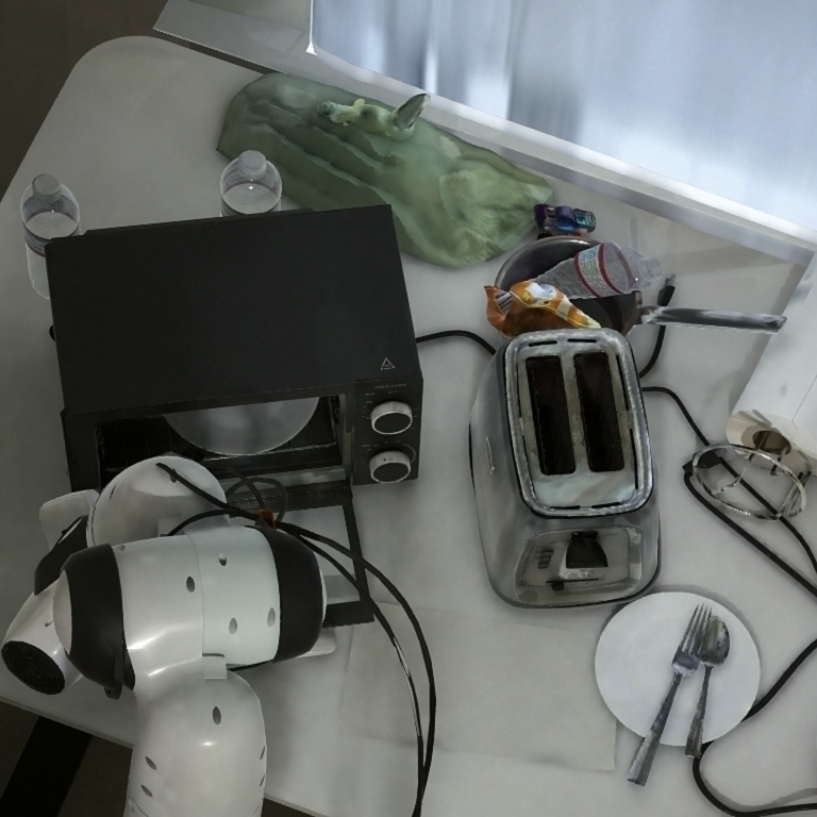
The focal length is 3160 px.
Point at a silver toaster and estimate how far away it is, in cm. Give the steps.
Position in the image: (574, 444)
Endpoints: (546, 331), (581, 608)
Apparent size = √((581 − 546)² + (608 − 331)²) = 279 px
Physical size ≈ 28.9 cm
Distance from the camera = focal length × physical size / apparent size = 3160 × 28.9 / 279 = 327.3 cm
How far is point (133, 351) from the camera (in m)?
3.140
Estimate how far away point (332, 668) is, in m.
3.222
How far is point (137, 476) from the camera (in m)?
2.583
